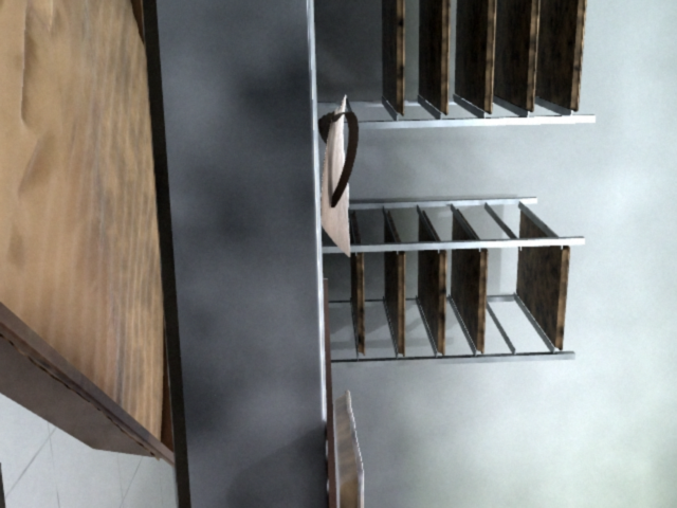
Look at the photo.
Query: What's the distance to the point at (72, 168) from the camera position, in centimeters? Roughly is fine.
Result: 71 cm
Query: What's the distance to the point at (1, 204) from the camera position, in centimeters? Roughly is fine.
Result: 54 cm
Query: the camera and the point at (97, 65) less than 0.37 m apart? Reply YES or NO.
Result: NO
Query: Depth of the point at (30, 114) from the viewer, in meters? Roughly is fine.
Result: 0.62 m
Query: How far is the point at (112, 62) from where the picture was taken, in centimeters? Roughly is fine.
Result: 86 cm
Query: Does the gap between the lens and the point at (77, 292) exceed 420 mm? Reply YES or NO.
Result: YES
